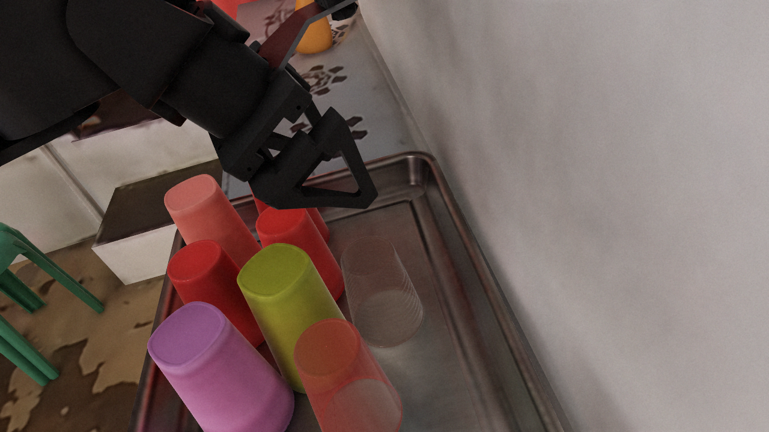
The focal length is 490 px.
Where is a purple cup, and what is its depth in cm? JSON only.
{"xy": [212, 345], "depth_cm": 35.1}
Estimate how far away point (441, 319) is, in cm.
47.7
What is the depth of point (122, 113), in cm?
184.3
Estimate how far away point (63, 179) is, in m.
1.848
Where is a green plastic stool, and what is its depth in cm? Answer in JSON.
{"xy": [21, 294], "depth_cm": 175.1}
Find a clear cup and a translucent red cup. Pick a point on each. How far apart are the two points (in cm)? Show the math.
Clear cup: at (389, 285), depth: about 42.8 cm
Translucent red cup: at (354, 393), depth: about 35.1 cm
Gap across the image: about 7.2 cm
Depth gap = 42.8 - 35.1 = 7.7 cm
Distance = sqrt(gap across the image^2 + depth gap^2) = sqrt(7.2^2 + 7.7^2) = 10.5 cm
